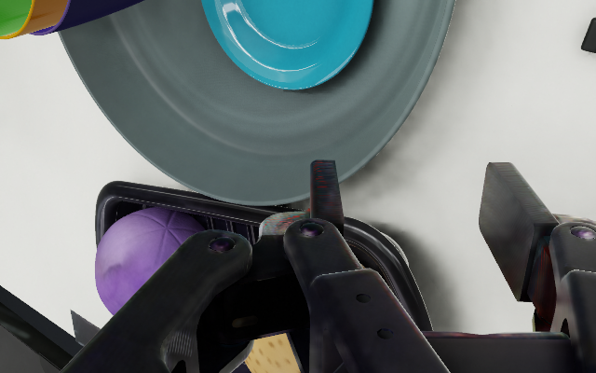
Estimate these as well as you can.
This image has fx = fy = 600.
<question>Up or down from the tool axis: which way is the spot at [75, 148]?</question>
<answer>down</answer>
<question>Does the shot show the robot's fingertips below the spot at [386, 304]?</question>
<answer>nope</answer>
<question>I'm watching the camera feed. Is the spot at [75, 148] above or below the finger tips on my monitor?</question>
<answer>above</answer>
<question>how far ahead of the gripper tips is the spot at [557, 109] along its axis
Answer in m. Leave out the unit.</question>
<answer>0.068</answer>
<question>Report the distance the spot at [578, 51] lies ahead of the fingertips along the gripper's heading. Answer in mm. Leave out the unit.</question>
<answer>67</answer>
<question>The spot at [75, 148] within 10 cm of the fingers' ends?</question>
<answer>nope</answer>
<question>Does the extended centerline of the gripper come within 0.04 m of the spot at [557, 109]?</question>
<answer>nope</answer>
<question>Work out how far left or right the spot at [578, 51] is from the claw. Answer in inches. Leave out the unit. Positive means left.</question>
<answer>-2.8</answer>
